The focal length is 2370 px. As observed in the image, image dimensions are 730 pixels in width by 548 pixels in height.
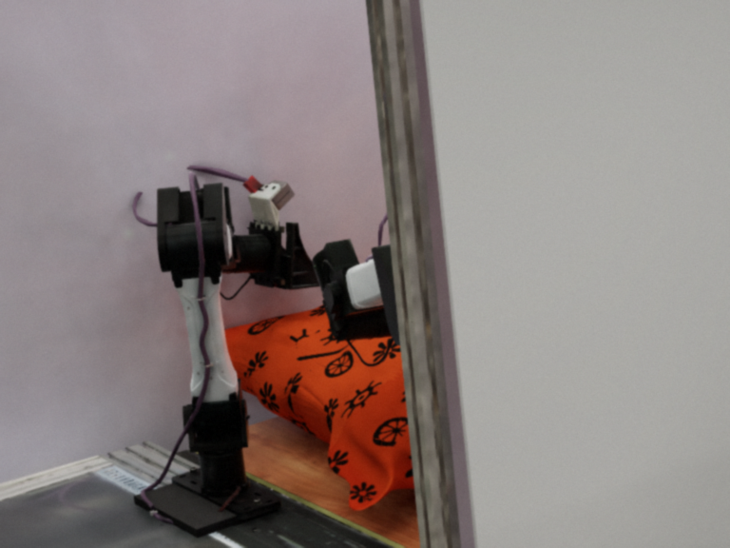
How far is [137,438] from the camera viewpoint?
3612 mm

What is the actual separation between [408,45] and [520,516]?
0.477 metres

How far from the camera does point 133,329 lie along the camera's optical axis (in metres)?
3.574

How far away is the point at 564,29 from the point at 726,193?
0.276 meters

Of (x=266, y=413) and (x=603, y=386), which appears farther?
(x=266, y=413)

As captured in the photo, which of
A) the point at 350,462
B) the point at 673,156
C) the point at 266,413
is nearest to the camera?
the point at 673,156

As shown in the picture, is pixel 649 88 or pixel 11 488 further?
pixel 11 488

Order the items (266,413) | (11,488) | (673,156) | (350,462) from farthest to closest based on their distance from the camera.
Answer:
(266,413), (11,488), (350,462), (673,156)

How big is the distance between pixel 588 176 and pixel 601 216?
4.4cm

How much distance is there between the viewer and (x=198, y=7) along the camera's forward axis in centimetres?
353.3

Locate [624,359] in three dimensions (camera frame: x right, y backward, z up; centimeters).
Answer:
(25.8, -235.1, -8.4)

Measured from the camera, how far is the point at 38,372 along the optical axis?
11.472ft

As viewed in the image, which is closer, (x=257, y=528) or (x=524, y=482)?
(x=524, y=482)

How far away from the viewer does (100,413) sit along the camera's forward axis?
3.568m

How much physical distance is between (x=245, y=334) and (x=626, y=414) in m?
1.337

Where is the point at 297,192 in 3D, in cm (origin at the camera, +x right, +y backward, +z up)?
(-10.4, -369.3, 12.7)

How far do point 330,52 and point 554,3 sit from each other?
1.475 metres

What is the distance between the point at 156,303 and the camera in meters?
3.588

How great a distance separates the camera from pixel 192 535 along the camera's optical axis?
10.584ft

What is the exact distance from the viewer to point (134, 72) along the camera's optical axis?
137.57 inches

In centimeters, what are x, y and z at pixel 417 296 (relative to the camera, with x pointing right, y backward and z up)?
(5.0, -224.6, -2.1)

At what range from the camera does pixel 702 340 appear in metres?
2.404

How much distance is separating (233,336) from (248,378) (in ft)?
0.317
